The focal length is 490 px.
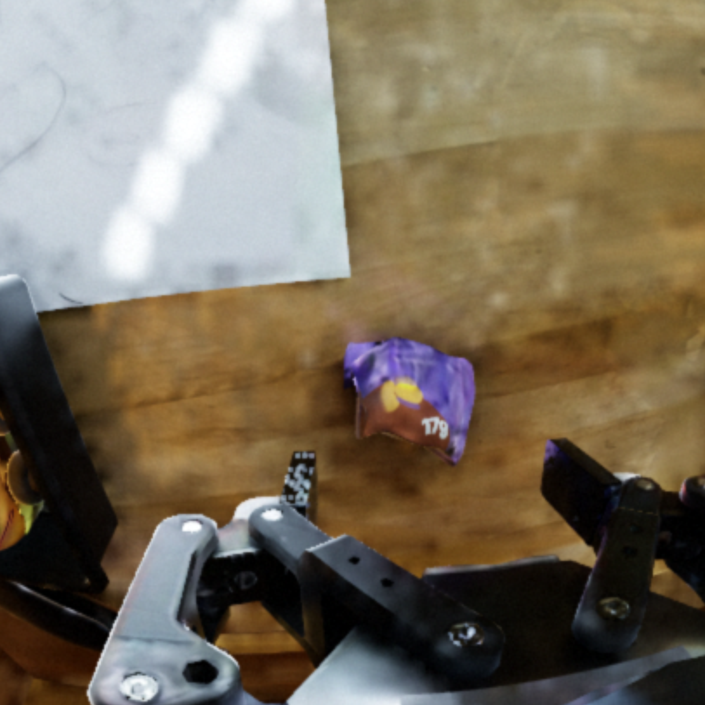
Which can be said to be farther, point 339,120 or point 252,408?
point 252,408

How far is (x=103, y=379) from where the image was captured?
213 millimetres

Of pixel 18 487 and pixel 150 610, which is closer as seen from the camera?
pixel 150 610

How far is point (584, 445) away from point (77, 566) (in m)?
0.28

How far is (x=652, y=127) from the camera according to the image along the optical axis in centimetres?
16.5

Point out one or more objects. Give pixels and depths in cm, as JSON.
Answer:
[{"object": "white sheet", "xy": [92, 42], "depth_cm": 14.4}]

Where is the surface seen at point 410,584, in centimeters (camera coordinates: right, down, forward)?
(1.0, 4.0, 7.8)

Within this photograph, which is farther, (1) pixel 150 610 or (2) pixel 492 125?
(2) pixel 492 125

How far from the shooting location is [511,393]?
0.716 feet

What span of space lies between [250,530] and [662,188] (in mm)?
206

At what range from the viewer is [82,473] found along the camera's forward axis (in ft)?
0.71

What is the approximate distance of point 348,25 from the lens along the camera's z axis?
15.1 cm

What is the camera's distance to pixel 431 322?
0.20 meters

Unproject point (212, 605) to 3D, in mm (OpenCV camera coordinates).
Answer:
(-33, 59, 101)

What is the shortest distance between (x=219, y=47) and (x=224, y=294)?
0.323 ft

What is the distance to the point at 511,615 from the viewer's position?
7.6 cm

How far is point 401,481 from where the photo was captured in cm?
24.0

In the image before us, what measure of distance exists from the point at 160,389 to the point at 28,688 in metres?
0.41
